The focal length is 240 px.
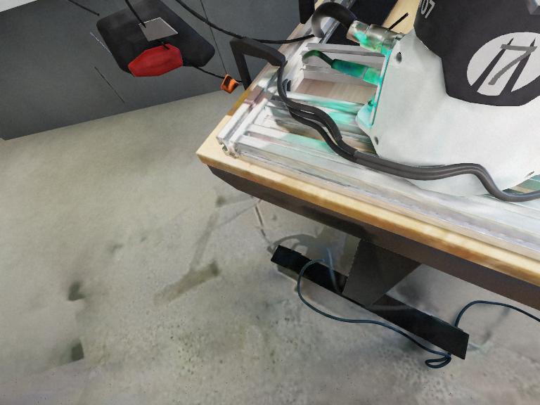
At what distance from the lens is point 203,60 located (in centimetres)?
52.8

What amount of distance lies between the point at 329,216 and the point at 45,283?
5.137ft

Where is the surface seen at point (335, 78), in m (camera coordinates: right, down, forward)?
(0.104, -0.196, 0.376)

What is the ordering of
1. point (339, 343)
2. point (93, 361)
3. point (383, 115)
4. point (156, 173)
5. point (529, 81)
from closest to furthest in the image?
point (529, 81), point (383, 115), point (339, 343), point (93, 361), point (156, 173)

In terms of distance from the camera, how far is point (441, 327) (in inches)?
27.22

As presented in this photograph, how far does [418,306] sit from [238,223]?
2.634 ft

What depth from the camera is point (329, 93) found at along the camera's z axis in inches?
14.67

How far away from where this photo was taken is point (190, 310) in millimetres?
1003

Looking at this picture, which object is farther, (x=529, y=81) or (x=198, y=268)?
(x=198, y=268)

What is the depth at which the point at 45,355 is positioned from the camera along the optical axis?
102.9cm

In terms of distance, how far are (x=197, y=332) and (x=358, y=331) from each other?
0.623 m

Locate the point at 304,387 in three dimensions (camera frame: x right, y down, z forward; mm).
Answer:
(115, 624, 800)

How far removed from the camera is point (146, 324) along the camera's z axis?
3.312ft

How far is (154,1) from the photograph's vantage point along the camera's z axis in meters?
0.442

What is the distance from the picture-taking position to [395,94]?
0.203 meters

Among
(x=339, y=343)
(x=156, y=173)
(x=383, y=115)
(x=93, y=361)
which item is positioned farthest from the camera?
(x=156, y=173)

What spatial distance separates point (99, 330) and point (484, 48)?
1.407 metres

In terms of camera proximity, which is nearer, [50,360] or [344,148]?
[344,148]

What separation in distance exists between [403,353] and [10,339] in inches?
66.20

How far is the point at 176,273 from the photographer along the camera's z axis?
1.099 m

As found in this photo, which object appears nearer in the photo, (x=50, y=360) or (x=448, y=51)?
(x=448, y=51)

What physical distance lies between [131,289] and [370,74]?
1.260 meters

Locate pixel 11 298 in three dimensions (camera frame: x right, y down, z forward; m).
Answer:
(-1.317, 0.489, 1.210)
